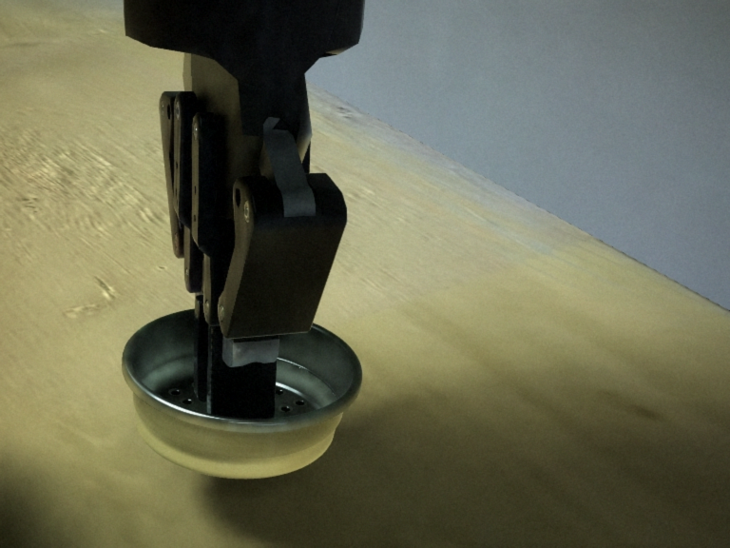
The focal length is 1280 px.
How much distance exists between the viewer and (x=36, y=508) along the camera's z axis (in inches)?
17.16

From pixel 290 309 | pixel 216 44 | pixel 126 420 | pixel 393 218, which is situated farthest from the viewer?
pixel 393 218

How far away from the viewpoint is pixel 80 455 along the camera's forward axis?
46.7 centimetres

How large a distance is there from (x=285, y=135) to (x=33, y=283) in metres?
0.27

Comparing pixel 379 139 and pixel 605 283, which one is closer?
pixel 605 283

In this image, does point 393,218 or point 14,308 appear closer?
point 14,308

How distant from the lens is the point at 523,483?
0.47 m

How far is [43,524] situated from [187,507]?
0.05 meters

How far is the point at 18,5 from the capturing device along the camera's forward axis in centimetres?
105.1

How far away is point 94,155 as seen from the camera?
29.46 inches

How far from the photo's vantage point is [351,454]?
481 millimetres

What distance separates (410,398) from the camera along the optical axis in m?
0.52

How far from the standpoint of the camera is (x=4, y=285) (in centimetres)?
58.6

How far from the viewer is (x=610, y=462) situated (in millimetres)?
490

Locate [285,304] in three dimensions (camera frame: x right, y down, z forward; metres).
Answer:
(-0.023, 0.009, 0.375)

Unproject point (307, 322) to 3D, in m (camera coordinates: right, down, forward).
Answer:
(-0.017, 0.015, 0.386)

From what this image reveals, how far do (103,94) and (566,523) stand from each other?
51.6cm

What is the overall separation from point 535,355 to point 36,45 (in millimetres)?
540

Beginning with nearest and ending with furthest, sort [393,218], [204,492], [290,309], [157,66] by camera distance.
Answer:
[290,309] → [204,492] → [393,218] → [157,66]

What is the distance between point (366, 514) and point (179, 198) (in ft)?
0.42

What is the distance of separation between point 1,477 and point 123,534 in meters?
0.06

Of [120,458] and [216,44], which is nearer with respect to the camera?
[216,44]

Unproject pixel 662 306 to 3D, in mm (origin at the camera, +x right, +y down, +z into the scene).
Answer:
(145, 16, 621)
